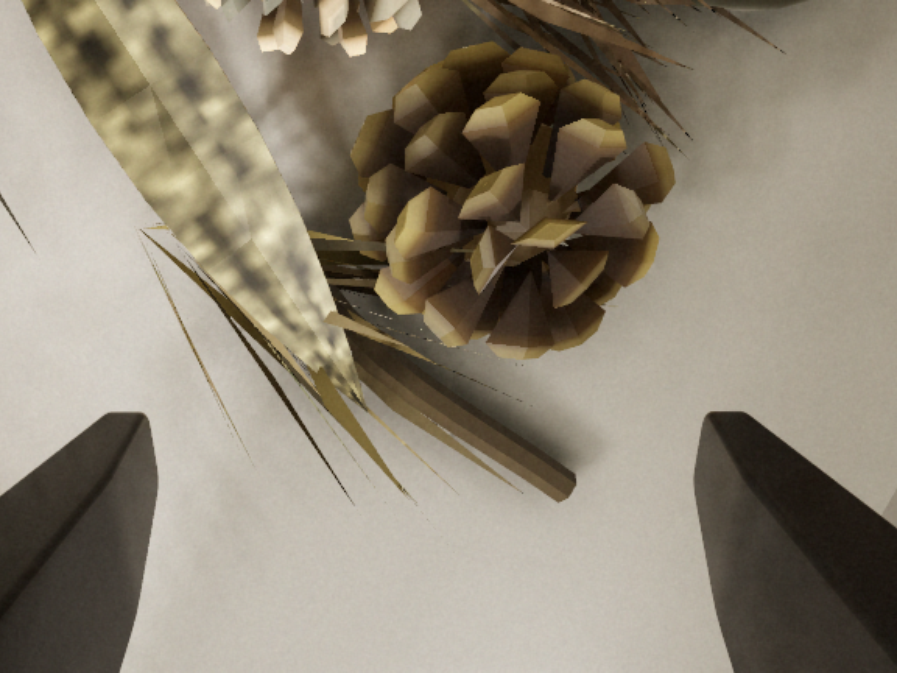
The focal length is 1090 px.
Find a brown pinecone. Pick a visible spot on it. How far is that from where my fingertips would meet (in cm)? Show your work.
Where the fingertips would meet: pixel (426, 451), depth ~ 11.8 cm
Brown pinecone: pixel (505, 190), depth ~ 14.9 cm
Forward = object depth - fingertip depth = 14.9 - 11.8 = 3.1 cm
Right of the fingertips ~ 1.1 cm
Down from the fingertips ~ -3.2 cm
Distance = sqrt(forward**2 + right**2 + down**2) = sqrt(3.1**2 + 1.1**2 + (-3.2)**2) = 4.6 cm
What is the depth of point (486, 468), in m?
0.205
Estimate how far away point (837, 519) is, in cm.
9.3
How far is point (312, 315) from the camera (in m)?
0.171
